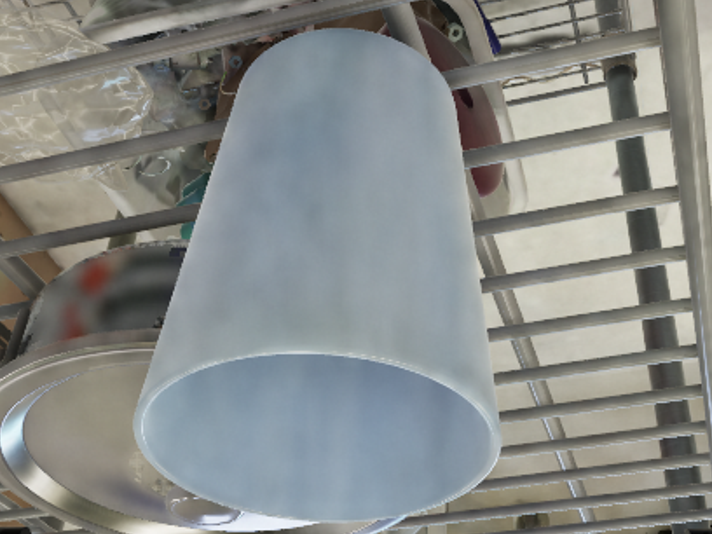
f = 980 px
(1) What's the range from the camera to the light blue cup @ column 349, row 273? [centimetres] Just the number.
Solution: 12.3
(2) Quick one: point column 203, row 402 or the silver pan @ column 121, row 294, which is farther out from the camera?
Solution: silver pan @ column 121, row 294
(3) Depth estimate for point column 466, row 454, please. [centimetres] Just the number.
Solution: 14.3
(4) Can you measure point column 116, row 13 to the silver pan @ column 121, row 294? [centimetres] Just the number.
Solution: 65.9
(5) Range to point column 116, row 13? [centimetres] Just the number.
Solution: 80.1
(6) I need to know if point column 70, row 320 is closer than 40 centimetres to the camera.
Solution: Yes
